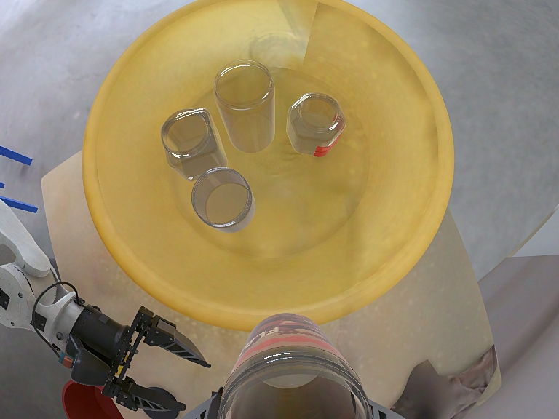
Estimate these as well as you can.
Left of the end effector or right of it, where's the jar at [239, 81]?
Left
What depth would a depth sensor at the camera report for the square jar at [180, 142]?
417mm
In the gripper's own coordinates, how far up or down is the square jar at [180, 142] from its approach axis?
Up: 90mm
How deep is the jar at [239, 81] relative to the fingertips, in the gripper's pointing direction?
305mm
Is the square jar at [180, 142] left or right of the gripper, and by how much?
Left: 166mm
